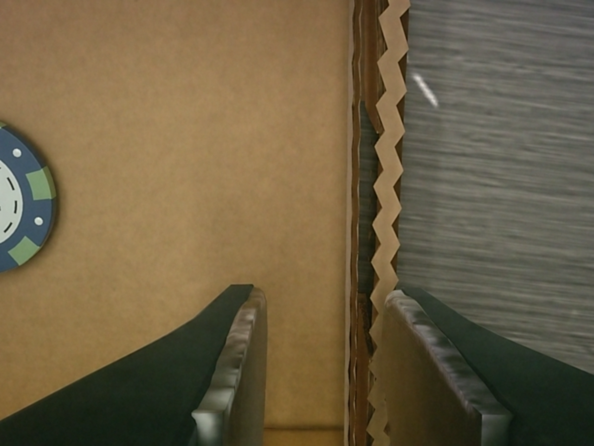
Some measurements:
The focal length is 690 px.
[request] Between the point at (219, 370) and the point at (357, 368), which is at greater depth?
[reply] The point at (357, 368)
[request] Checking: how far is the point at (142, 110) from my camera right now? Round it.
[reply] 0.16 metres
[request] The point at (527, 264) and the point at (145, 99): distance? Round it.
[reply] 0.10 metres
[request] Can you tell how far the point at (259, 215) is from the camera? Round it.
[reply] 0.17 metres
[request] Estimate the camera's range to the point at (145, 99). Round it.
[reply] 0.16 metres
